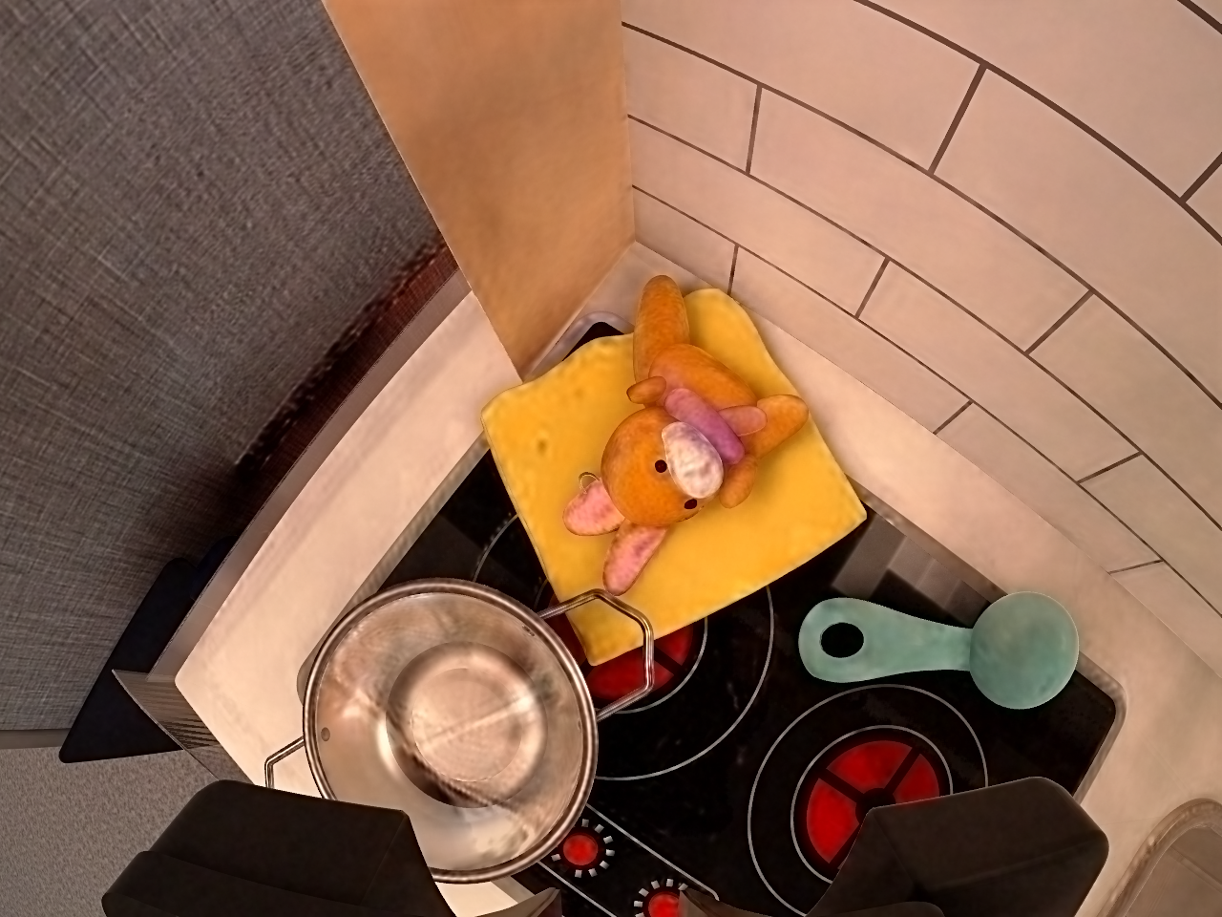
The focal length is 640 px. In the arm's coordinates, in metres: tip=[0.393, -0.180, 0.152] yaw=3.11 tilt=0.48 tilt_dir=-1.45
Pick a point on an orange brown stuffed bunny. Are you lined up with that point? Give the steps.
Orange brown stuffed bunny: at (666, 450)
Where the gripper would land: (633, 828)
Error right in the picture: about 0.011 m
Error up in the picture: about 0.122 m
Picture right, in the arm's axes = (cos(yaw), sin(yaw)) = (cos(3.11), sin(3.11)) = (-1.000, 0.032)
Picture up, in the arm's axes = (-sin(yaw), cos(yaw)) = (-0.032, -1.000)
Move = error right * picture right + error up * picture up = 0.011 * (-1.000, 0.032) + 0.122 * (-0.032, -1.000) = (-0.015, -0.122) m
Goal = tip + move = (0.393, -0.180) + (-0.015, -0.122) = (0.378, -0.302) m
Length of the move = sqrt((-0.015)^2 + (-0.122)^2) = 0.123 m
Lined up (within 0.02 m)? 0.123 >= 0.02, so no
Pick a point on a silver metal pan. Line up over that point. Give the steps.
Silver metal pan: at (487, 772)
Where the gripper would land: (633, 828)
Error right in the picture: about -0.051 m
Error up in the picture: about 0.017 m
Picture right, in the arm's axes = (cos(yaw), sin(yaw)) = (cos(3.11), sin(3.11)) = (-1.000, 0.032)
Picture up, in the arm's axes = (-sin(yaw), cos(yaw)) = (-0.032, -1.000)
Move = error right * picture right + error up * picture up = -0.051 * (-1.000, 0.032) + 0.017 * (-0.032, -1.000) = (0.050, -0.019) m
Goal = tip + move = (0.393, -0.180) + (0.050, -0.019) = (0.443, -0.199) m
Length of the move = sqrt(0.050^2 + (-0.019)^2) = 0.053 m
Already lined up (within 0.02 m)? 0.053 >= 0.02, so no
